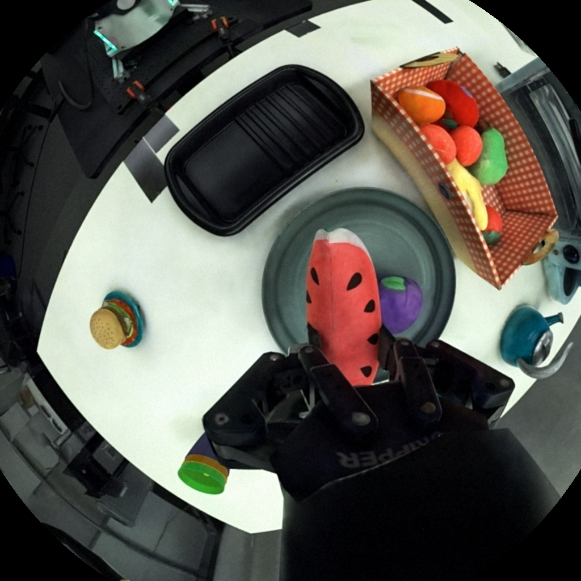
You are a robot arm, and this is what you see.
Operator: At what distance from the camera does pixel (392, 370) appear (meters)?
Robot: Roughly 0.122 m from the viewpoint.
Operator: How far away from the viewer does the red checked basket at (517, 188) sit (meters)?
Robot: That's 0.205 m.
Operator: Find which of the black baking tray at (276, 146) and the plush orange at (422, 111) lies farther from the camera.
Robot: Farther: the black baking tray
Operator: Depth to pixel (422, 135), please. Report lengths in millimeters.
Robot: Depth: 163 mm.
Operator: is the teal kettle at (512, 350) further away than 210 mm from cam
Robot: yes
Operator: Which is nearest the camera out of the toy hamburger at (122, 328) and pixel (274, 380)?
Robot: Closer: pixel (274, 380)
